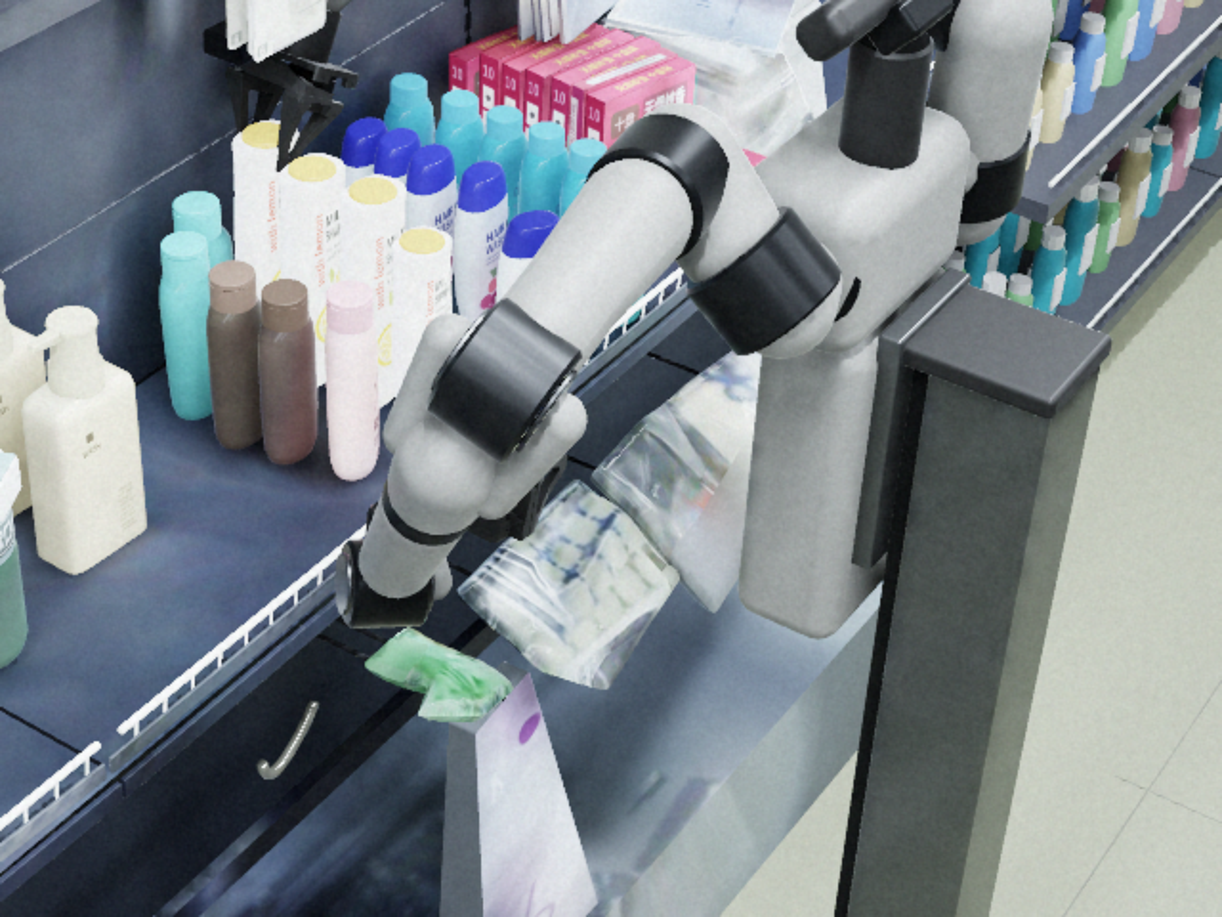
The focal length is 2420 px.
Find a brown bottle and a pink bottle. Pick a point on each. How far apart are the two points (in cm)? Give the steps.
Brown bottle: pixel (281, 432), depth ≈ 207.5 cm
Pink bottle: pixel (361, 444), depth ≈ 206.5 cm
Difference across the image ≈ 7.1 cm
Depth difference = 207.5 - 206.5 = 1.0 cm
Distance = √(difference across the image² + depth difference²) = √(7.1² + 1.0²) = 7.2 cm
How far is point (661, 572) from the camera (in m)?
2.43
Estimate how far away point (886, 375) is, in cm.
180.8
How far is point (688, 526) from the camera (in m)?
2.48
